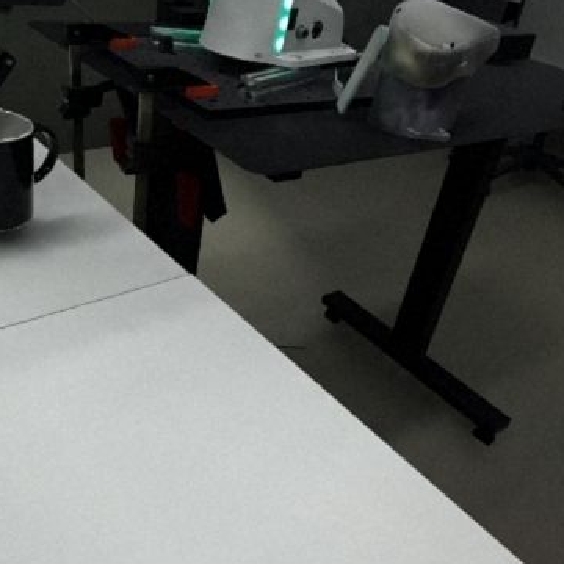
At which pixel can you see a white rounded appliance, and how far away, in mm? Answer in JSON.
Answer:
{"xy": [414, 61], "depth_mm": 705}

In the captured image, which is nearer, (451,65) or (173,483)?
(173,483)

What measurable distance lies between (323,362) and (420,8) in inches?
44.28

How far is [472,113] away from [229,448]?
0.660 metres

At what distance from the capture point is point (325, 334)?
182.1cm

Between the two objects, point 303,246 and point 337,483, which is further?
point 303,246

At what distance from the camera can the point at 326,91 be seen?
2.750ft

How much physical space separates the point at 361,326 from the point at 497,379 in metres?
0.399

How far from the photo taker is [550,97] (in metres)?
1.090

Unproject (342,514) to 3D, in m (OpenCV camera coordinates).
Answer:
(0.039, 0.154, 0.428)

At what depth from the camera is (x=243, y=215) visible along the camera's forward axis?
2362mm

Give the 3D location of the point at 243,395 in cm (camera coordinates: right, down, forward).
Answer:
(-3.1, 9.0, 50.6)

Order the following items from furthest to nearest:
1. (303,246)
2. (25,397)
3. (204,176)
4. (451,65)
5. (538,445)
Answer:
(303,246)
(538,445)
(204,176)
(451,65)
(25,397)

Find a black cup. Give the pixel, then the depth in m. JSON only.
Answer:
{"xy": [3, 154], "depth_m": 0.564}

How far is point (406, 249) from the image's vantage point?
7.663 ft

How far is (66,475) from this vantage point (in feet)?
1.360

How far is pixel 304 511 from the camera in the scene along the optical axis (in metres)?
0.425

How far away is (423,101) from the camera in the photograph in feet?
2.444

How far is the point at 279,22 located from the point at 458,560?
624mm
